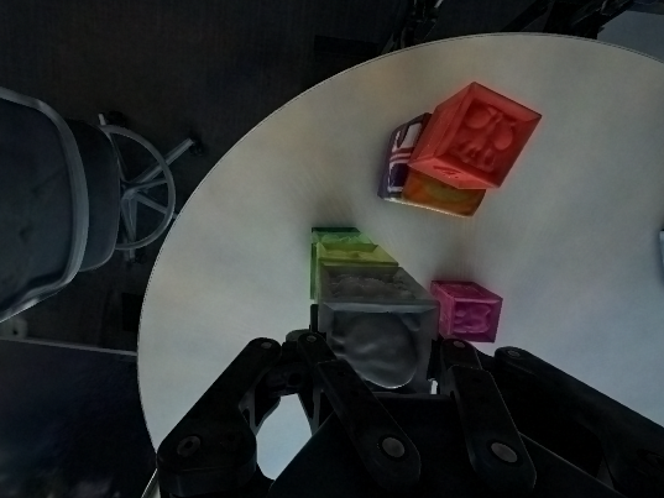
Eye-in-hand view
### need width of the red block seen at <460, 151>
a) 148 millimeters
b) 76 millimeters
b) 76 millimeters

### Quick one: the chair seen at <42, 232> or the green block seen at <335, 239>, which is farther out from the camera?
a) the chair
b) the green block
a) the chair

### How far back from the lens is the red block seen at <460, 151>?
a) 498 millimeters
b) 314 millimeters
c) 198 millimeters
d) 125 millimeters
c) 198 millimeters

